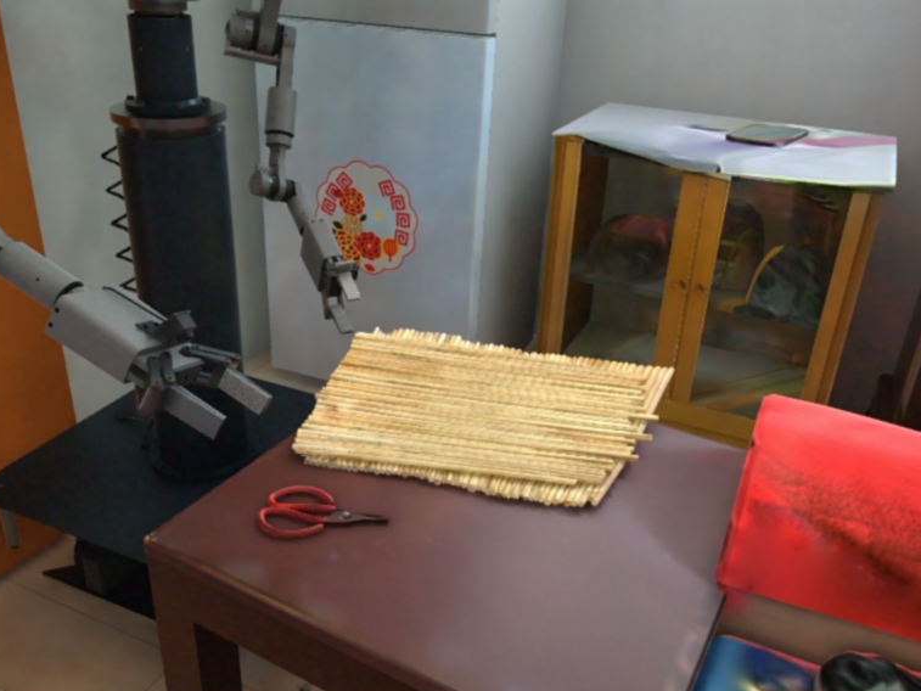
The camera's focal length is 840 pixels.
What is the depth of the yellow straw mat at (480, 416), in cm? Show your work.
Actual size ~ 49.1 cm
Opposite edges: (320, 392), (650, 442)
Apparent size = sqrt((650 - 320)**2 + (442 - 392)**2) = 334 px
Depth = focal length * actual size / apparent size = 840 * 49.1 / 334 = 123.5 cm
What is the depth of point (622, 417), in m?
1.237
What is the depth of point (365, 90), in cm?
179.9
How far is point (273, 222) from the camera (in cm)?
203.2
